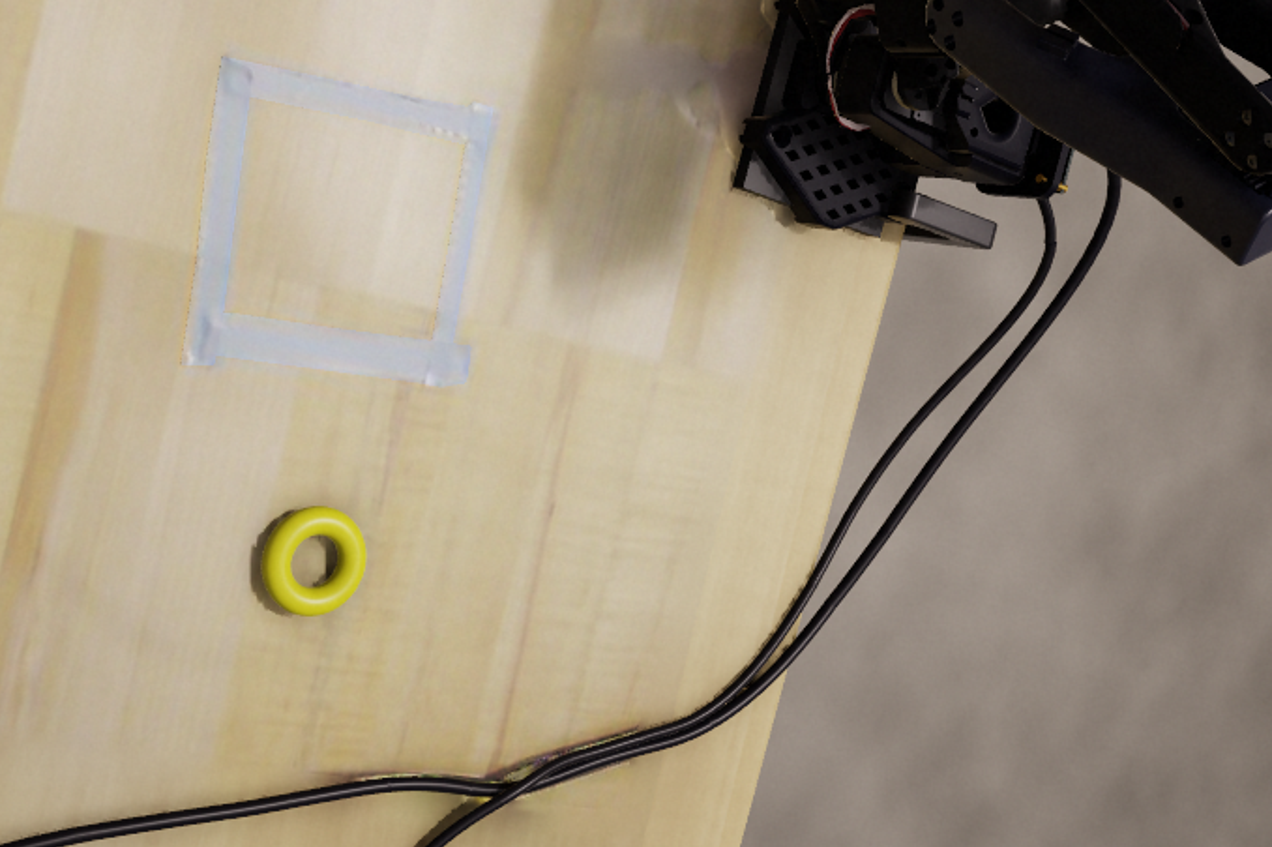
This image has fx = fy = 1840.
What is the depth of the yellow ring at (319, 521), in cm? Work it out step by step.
Physical size ~ 4.0 cm
Edges: (273, 601), (353, 521)
Size in pixels = sqrt((353 - 273)**2 + (601 - 521)**2) = 113 px
Distance = focal length * physical size / size in pixels = 1840 * 4.0 / 113 = 65.1 cm
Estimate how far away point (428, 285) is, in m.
0.675
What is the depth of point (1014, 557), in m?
2.049
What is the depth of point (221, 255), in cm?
62.9
